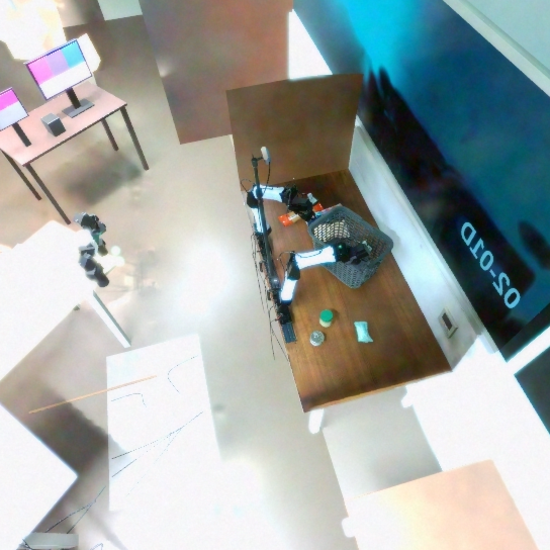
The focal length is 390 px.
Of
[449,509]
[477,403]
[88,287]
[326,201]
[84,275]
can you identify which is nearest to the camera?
[449,509]

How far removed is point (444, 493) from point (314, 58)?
3085mm

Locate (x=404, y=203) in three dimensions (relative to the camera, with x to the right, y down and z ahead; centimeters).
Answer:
(73.1, -39.9, 222.3)

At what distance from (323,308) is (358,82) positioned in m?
1.363

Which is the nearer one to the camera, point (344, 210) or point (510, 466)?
point (510, 466)

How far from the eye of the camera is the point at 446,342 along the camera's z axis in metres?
2.038

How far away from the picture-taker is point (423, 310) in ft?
7.306

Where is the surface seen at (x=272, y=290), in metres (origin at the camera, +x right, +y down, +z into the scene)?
(-0.013, 0.093, 2.321)

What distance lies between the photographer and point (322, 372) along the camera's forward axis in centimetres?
206.0

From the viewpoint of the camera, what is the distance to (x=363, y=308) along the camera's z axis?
2.267 m

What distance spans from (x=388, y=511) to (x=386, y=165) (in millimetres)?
1828

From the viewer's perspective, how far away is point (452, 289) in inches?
74.38

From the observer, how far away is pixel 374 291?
7.643 feet

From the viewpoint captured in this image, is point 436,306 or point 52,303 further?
point 52,303

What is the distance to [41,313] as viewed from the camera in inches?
92.84

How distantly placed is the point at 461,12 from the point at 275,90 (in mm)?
1067

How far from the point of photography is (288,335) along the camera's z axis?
7.122ft
